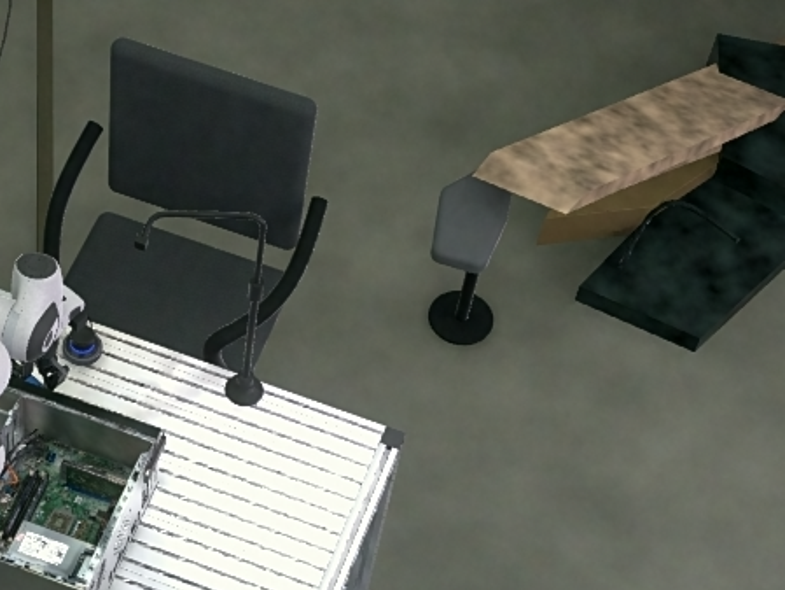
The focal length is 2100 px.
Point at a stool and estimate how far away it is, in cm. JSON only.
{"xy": [460, 321], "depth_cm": 505.7}
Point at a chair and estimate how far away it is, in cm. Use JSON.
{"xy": [200, 153], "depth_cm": 434.7}
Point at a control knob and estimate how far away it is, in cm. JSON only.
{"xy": [77, 349], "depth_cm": 401.1}
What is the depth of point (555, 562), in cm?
471.9
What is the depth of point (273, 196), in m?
4.37
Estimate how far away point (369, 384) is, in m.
4.96
